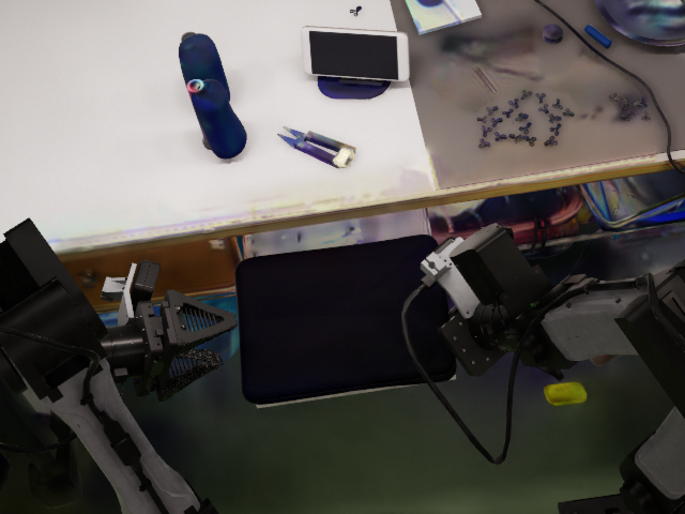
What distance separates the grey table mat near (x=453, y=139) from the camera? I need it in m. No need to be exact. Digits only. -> 1.4
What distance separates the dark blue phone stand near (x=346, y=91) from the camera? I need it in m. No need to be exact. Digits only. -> 1.5
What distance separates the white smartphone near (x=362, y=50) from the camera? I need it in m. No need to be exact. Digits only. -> 1.4
